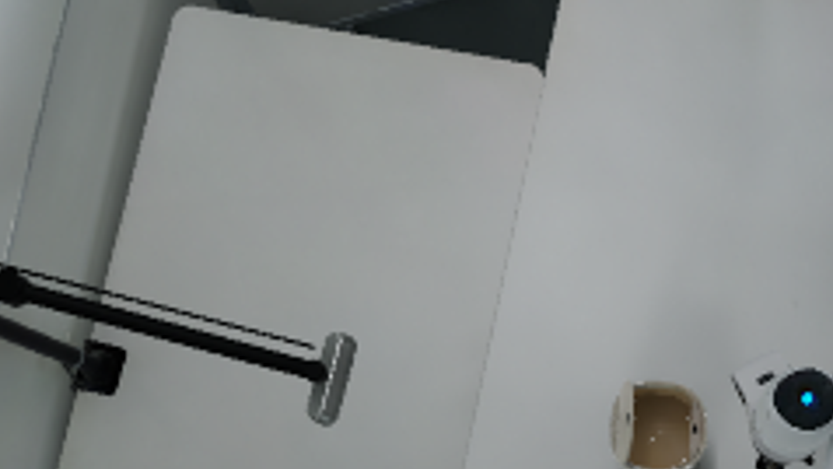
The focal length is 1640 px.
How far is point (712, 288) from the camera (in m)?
2.441
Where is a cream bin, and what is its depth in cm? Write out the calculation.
Position in the image: (656, 439)
Opposite edges: (609, 428), (706, 428)
Size in pixels = 706 - 609 = 97 px
Physical size ≈ 13.6 cm
Distance from the camera = focal length * physical size / size in pixels = 1640 * 13.6 / 97 = 229.9 cm
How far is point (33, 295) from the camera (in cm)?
148.6
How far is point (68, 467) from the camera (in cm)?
245.1
